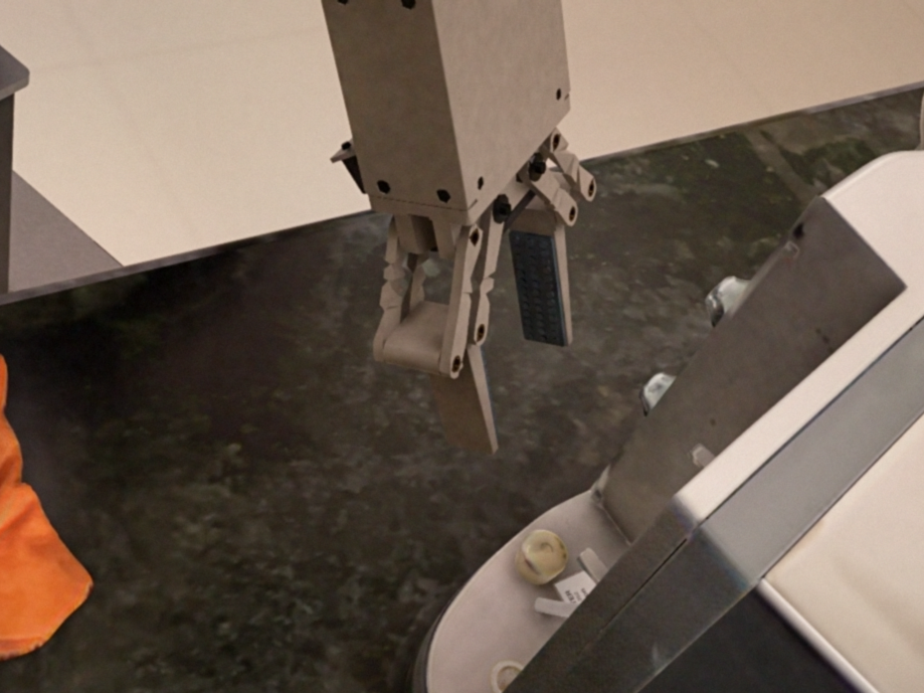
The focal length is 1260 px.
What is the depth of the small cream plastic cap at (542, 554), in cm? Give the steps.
Real size ≈ 2.4 cm
Opposite edges: (521, 576), (559, 537)
Apparent size = sqrt((559 - 521)^2 + (576 - 537)^2) = 54 px
Depth = focal length * real size / apparent size = 1260 * 2.4 / 54 = 56.0 cm
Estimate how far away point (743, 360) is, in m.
0.499
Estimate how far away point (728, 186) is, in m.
0.837
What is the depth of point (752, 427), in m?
0.370
